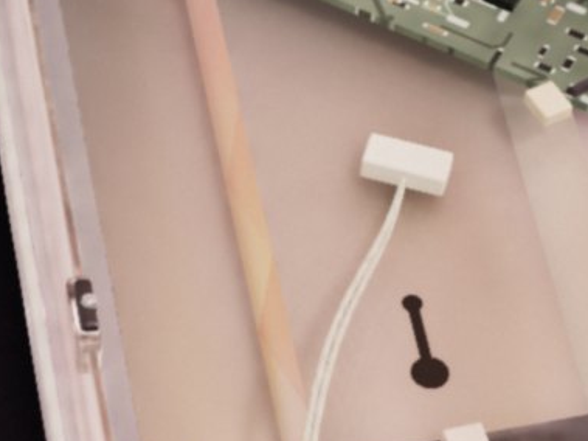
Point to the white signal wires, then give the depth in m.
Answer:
(422, 173), 0.511 m

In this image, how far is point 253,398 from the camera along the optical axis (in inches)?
20.28

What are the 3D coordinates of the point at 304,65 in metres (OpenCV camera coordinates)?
(0.002, -0.024, 0.533)

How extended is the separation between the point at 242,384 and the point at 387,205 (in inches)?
1.38

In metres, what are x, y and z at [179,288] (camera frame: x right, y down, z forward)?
(-0.018, 0.011, 0.528)

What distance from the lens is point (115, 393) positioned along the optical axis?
1.853 ft

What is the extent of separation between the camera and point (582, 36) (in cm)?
52.8

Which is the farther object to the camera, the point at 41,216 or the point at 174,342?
the point at 41,216

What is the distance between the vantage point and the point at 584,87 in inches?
20.17

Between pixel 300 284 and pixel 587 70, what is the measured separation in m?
0.06

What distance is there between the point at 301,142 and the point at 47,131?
52 mm

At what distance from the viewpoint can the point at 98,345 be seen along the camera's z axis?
1.710 ft

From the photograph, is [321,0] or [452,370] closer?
[452,370]

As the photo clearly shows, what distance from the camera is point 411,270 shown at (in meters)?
0.51

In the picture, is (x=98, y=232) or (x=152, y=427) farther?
(x=98, y=232)

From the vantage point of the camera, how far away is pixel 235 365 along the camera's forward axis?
0.52 meters

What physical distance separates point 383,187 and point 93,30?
0.226ft

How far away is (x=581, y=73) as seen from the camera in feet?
1.72
